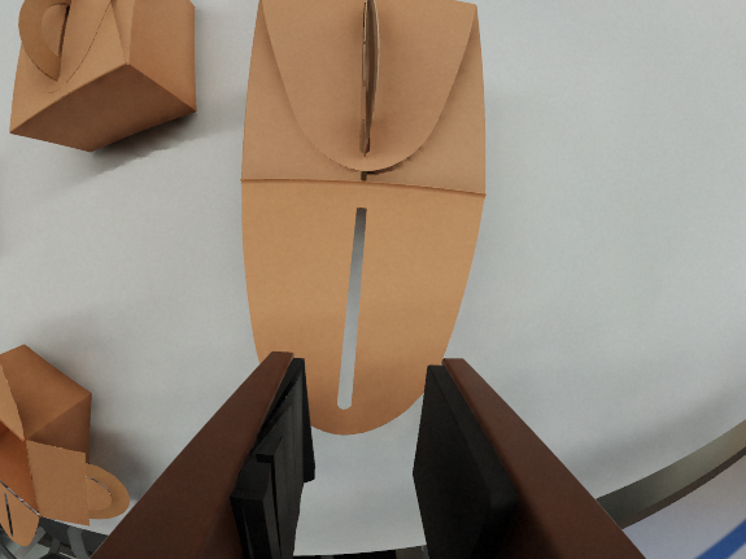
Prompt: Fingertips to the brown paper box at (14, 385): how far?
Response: Around 29.7 cm, I'd say.

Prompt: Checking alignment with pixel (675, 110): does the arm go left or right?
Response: My answer: right.

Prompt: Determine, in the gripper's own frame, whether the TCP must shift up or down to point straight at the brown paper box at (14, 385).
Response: In gripper coordinates, pointing straight at the brown paper box at (14, 385) requires the gripper to move down.

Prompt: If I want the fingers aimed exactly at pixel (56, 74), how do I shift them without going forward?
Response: You'd go 15.6 cm to the left and 13.0 cm up.

